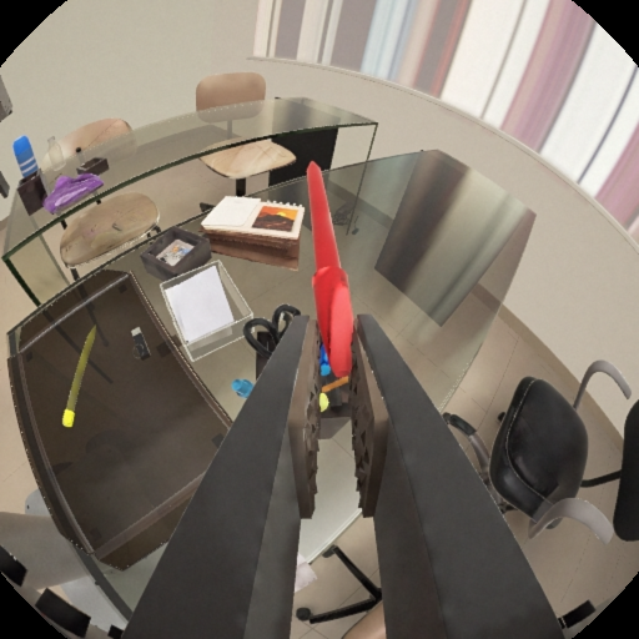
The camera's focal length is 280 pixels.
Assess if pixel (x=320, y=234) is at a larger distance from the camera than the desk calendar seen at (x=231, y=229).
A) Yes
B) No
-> B
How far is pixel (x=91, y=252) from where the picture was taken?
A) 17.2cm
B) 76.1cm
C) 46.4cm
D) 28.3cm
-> B
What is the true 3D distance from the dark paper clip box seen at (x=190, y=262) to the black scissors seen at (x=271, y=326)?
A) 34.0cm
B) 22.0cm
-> B
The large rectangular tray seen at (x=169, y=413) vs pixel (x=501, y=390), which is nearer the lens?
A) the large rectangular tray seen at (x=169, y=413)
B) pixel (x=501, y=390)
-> A
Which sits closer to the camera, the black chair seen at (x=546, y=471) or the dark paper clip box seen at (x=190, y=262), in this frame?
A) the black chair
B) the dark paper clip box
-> B
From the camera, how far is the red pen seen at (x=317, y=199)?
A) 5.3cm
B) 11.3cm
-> B
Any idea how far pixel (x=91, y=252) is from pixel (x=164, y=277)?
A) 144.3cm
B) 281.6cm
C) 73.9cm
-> C
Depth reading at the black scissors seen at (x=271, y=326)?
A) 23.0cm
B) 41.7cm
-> A
